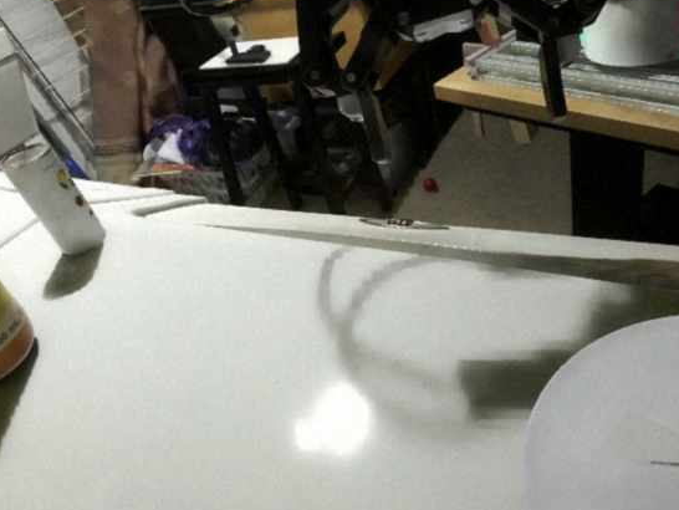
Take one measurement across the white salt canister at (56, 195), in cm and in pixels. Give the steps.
Physical size ≈ 4.0 cm
Edges: (34, 213), (74, 183)
Size in pixels = √((74 - 34)² + (213 - 183)²) = 50 px
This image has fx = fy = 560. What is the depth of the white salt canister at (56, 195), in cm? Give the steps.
Depth = focal length · physical size / size in pixels = 560 · 4.0 / 50 = 44.8 cm
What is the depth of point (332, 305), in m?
0.372
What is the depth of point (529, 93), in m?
0.866
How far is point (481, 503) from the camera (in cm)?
24.8
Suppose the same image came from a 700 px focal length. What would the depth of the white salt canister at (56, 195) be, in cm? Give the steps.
Depth = focal length · physical size / size in pixels = 700 · 4.0 / 50 = 56.0 cm
